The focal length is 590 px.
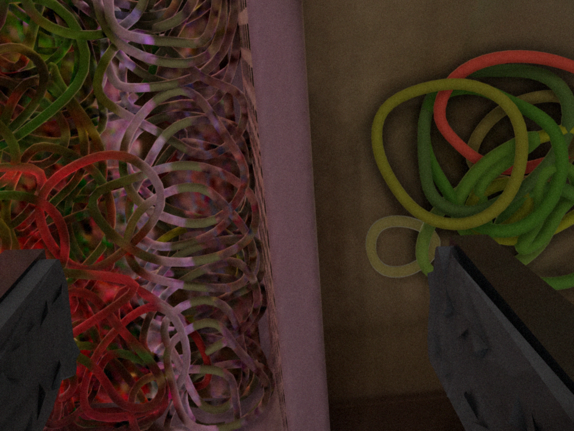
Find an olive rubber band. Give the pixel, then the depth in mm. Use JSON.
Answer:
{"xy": [484, 130], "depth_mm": 141}

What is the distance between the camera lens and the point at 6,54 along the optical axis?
135 millimetres

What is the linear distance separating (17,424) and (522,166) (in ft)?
0.38

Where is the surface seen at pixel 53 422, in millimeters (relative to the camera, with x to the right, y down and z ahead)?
(-63, 56, 160)

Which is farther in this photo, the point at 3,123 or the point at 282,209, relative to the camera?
the point at 3,123

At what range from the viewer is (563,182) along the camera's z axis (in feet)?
0.45

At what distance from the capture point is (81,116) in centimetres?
13.3

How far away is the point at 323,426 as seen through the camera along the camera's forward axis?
117 millimetres

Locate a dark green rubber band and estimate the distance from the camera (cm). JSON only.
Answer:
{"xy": [471, 211], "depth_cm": 14.1}

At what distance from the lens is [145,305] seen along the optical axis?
0.475ft

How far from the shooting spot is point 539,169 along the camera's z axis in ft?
0.46

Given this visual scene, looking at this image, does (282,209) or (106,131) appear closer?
(282,209)

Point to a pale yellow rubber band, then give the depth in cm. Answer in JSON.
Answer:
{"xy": [400, 221], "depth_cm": 15.0}

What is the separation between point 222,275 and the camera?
0.15 metres

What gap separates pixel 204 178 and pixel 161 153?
0.039 ft

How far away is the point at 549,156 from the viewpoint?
0.14 m

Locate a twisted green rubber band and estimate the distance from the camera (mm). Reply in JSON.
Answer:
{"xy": [488, 174], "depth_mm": 140}

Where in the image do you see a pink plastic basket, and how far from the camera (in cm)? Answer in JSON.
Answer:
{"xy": [295, 315], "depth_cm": 10.7}

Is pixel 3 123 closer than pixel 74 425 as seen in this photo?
Yes

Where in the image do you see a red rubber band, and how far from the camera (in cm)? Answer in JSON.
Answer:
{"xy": [554, 61], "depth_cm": 13.0}

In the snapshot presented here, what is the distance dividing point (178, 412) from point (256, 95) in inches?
3.74

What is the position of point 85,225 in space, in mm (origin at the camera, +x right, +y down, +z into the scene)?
(-51, 2, 150)

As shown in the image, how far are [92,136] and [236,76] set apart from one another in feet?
0.12
